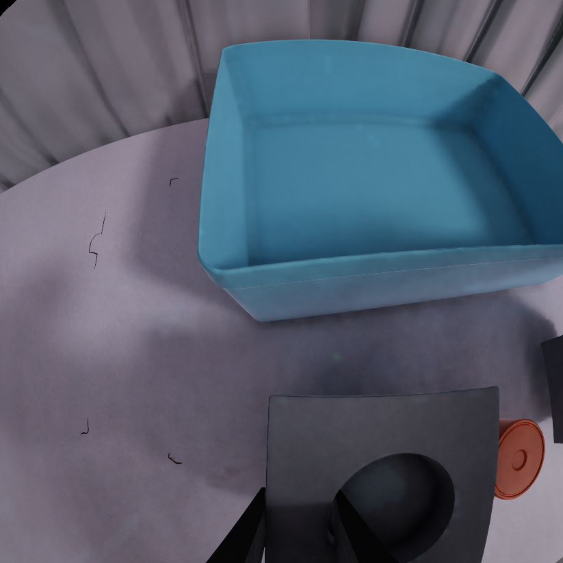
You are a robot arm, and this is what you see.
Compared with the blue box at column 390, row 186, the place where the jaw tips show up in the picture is lower.
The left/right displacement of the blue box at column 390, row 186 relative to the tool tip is 90 millimetres to the right.
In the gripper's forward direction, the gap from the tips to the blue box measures 203 millimetres.
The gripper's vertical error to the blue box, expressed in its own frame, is 134 millimetres up.
